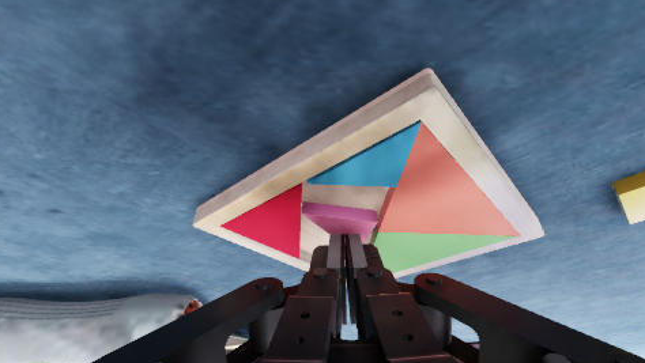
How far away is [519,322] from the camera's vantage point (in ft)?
0.276

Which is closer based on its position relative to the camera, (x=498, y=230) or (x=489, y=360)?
(x=489, y=360)

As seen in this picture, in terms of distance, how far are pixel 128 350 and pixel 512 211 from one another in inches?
5.58

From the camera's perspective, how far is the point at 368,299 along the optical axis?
0.089 metres

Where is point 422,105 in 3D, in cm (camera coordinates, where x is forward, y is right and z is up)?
(9.4, 2.8, 2.1)

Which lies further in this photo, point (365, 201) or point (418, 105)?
point (365, 201)

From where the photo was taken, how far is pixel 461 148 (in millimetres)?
109

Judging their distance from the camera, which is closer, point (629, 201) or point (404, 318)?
point (404, 318)

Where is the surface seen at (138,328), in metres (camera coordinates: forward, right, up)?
(0.215, -0.112, -0.090)

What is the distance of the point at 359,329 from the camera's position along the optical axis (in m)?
0.114

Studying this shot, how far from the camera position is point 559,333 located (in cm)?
7.9

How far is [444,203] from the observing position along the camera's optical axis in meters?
0.136

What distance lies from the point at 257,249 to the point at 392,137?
97mm

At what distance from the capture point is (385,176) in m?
0.121

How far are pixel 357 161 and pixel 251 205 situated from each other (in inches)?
1.94

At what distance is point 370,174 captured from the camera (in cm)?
12.0

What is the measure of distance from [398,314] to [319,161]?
0.054 m
